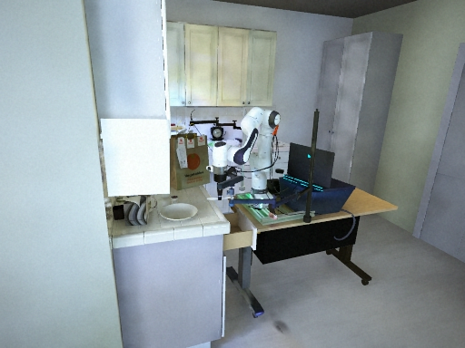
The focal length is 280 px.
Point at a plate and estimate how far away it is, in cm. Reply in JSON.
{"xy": [180, 214], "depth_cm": 164.7}
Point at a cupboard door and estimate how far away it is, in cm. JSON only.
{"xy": [194, 91], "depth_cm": 333.5}
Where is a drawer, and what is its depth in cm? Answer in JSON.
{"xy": [242, 227], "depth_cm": 187.0}
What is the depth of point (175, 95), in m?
3.279
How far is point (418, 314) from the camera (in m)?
2.201
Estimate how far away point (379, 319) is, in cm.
214.5
